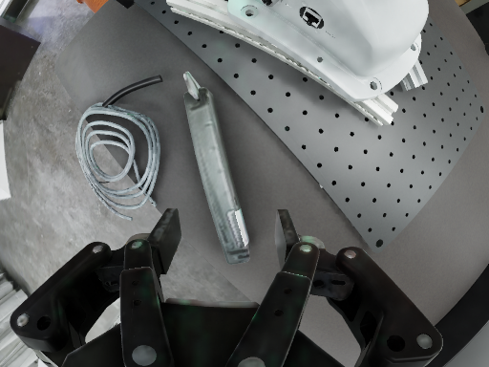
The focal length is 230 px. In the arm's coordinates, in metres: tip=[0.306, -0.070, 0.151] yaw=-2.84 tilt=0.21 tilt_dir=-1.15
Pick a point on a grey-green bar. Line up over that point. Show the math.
Grey-green bar: pixel (212, 142)
Going straight down, the gripper lands at: (237, 188)
Offset right in the image ≈ -0.021 m
Offset up in the image ≈ 0.048 m
Image right, in the arm's axes = (cos(yaw), sin(yaw)) = (cos(-2.84), sin(-2.84)) = (-0.955, -0.297)
Image up, in the arm's axes = (-sin(yaw), cos(yaw)) = (0.297, -0.955)
Move = offset right × image right + offset up × image up = -0.021 × (-0.955, -0.297) + 0.048 × (0.297, -0.955) = (0.034, -0.040) m
New position = tip + move = (0.306, -0.070) + (0.034, -0.040) = (0.340, -0.110) m
Distance to move = √(0.034² + (-0.040)²) = 0.052 m
Lined up before the move (within 0.02 m)? 0.052 ≥ 0.02, so no
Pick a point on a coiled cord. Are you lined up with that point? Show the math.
Coiled cord: pixel (116, 111)
Going straight down, the gripper lands at: (237, 188)
Offset right in the image ≈ -0.135 m
Offset up in the image ≈ 0.089 m
Image right, in the arm's axes = (cos(yaw), sin(yaw)) = (cos(-2.84), sin(-2.84)) = (-0.955, -0.297)
Image up, in the arm's axes = (-sin(yaw), cos(yaw)) = (0.297, -0.955)
Move = offset right × image right + offset up × image up = -0.135 × (-0.955, -0.297) + 0.089 × (0.297, -0.955) = (0.155, -0.045) m
New position = tip + move = (0.306, -0.070) + (0.155, -0.045) = (0.461, -0.115) m
Distance to move = √(0.155² + (-0.045)²) = 0.161 m
Lined up (within 0.02 m)? 0.161 ≥ 0.02, so no
